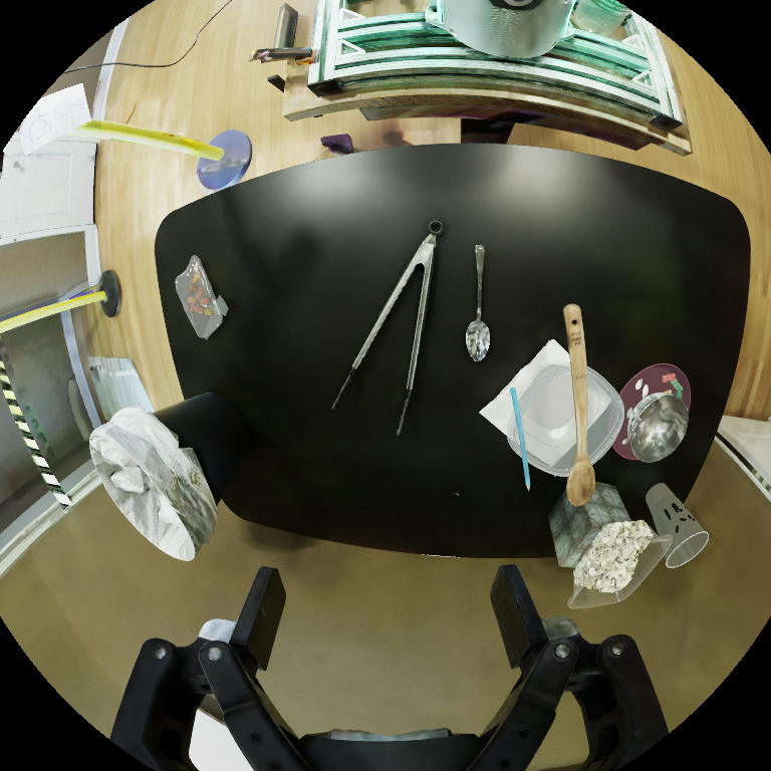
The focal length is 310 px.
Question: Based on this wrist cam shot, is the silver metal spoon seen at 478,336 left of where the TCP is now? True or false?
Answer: false

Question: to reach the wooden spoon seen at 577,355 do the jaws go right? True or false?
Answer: true

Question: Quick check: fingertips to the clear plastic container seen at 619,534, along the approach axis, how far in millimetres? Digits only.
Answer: 165

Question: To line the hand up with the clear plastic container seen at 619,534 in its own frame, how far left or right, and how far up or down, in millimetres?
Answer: right by 346 and down by 200

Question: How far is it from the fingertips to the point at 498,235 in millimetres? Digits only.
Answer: 413

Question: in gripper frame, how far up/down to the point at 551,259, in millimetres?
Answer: up by 172

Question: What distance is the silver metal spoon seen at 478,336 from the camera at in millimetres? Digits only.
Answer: 434

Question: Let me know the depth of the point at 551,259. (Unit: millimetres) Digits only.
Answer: 368

